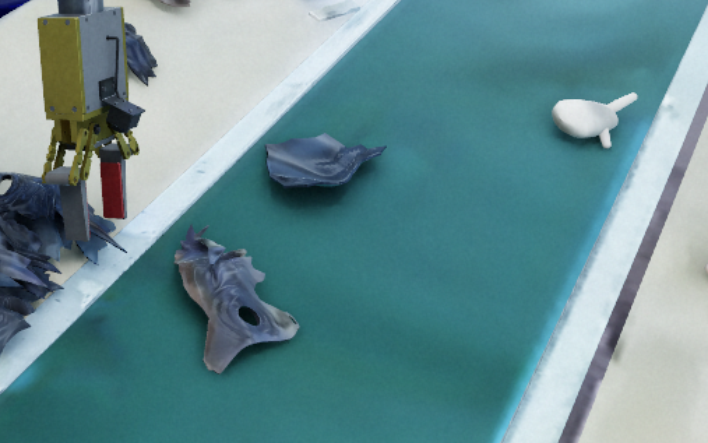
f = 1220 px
Prompt: Say how far the dark jagged sheet @ [338, 161] is from the spot at [557, 21].
Response: 0.56 m

Prompt: Need depth of the dark jagged sheet @ [338, 161] from the camera.
Response: 1.39 m

Prompt: Need the farther of the spot at [469, 45] and the spot at [592, 274] from the camera.
Response: the spot at [469, 45]

